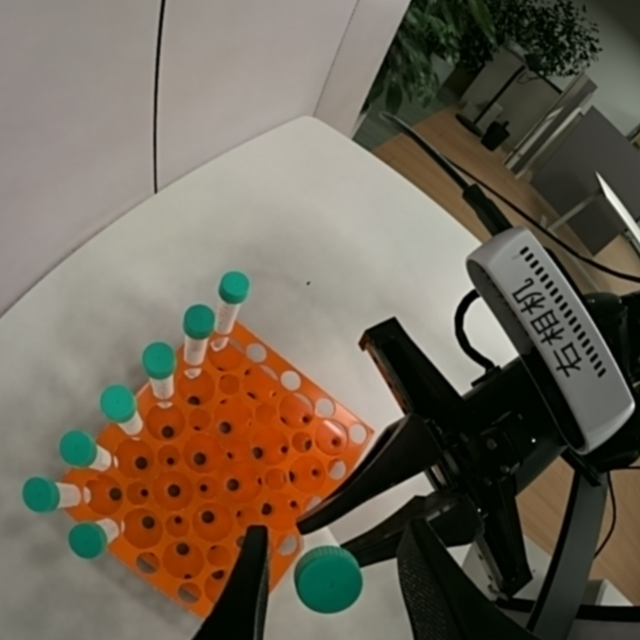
<question>what is distance of the orange test tube rack at pixel 210,397 to the camera
Give it in cm.</question>
<answer>29.6 cm</answer>
<question>What's the as-the-crow-flies distance from the orange test tube rack at pixel 210,397 to the surface at 370,102 (cm)?</question>
<answer>116.2 cm</answer>
<question>How far back from the lens is the surface at 475,294 (cm)?</question>
<answer>19.7 cm</answer>
<question>i need the depth for the surface at 370,102
Give it in cm.</question>
<answer>105.8 cm</answer>
<question>The surface at 617,342 — depth (cm)?</question>
<answer>17.2 cm</answer>
